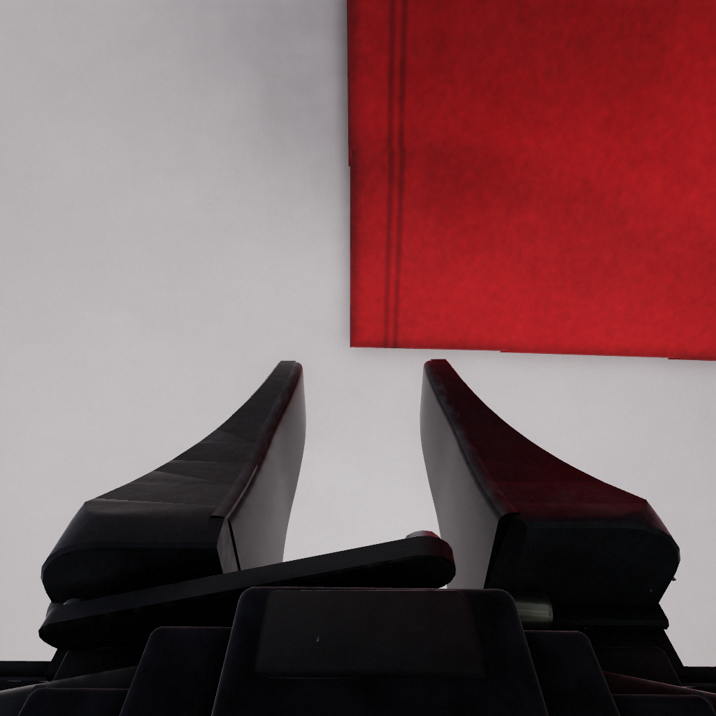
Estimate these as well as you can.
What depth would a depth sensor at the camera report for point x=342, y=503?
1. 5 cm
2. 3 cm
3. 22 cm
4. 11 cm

3

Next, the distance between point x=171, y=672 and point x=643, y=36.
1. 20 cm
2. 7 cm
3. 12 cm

1

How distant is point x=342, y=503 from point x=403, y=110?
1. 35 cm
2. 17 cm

2

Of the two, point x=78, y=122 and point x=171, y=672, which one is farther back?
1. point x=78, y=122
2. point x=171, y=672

1

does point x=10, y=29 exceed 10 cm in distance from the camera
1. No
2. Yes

2

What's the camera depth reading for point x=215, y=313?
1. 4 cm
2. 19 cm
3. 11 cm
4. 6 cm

2

